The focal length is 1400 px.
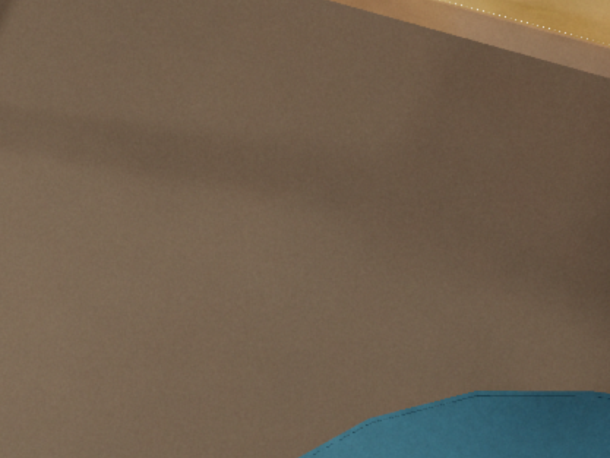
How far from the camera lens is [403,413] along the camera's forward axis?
0.897 meters

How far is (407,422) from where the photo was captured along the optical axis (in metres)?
0.894

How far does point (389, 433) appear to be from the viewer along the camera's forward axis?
895 millimetres

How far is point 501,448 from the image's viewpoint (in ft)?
2.863
